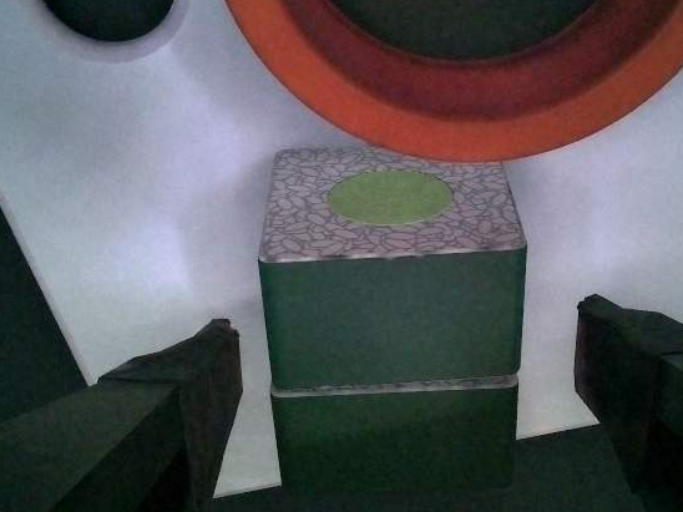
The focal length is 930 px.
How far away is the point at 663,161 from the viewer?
0.520 ft

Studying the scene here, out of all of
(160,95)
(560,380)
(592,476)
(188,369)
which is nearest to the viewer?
(188,369)

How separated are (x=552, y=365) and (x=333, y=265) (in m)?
0.07

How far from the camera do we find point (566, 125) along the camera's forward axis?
122 mm

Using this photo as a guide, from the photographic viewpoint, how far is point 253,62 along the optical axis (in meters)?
0.15

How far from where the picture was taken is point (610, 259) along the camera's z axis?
169 mm

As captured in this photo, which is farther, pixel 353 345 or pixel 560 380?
pixel 560 380

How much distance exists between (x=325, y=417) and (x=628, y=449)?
0.04 m

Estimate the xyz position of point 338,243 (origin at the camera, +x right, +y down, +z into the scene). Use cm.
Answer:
(0.0, -0.2, 12.8)

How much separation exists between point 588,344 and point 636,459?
19 millimetres

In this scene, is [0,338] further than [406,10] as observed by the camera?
Yes

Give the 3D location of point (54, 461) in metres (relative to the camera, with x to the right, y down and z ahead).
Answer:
(-0.028, 0.020, 0.093)

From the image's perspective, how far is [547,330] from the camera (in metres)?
0.18

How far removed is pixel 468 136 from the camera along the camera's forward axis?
123 mm

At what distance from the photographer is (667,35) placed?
11.5cm

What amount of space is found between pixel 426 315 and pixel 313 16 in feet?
0.14

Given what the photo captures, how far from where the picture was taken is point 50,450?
0.10 m
